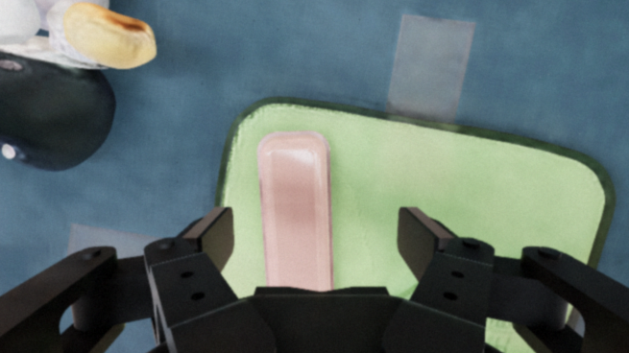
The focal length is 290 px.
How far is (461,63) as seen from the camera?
8.09 inches

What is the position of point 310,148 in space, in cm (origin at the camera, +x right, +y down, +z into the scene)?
(-0.3, -1.9, 18.5)

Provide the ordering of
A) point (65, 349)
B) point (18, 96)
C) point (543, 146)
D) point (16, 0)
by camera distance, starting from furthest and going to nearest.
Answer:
1. point (543, 146)
2. point (18, 96)
3. point (16, 0)
4. point (65, 349)

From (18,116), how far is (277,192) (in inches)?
5.72

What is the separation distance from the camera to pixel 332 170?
21.4cm

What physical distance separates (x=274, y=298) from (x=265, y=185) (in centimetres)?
13.2

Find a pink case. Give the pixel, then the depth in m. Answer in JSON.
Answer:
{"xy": [298, 232], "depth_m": 0.196}

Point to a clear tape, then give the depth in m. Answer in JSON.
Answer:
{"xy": [415, 75], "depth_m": 0.206}

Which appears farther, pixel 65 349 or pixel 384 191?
pixel 384 191

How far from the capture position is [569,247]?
230mm

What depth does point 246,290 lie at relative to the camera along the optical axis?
231 millimetres

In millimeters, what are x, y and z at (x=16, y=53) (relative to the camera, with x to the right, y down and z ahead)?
(-148, -61, 138)

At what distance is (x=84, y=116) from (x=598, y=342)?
0.749 ft

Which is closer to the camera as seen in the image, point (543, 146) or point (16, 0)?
point (16, 0)

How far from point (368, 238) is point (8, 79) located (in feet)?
0.772

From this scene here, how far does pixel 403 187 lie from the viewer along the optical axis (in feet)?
0.715

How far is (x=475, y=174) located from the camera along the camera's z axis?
0.713 ft

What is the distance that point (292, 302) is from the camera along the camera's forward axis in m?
0.062

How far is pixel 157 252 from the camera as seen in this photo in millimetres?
81
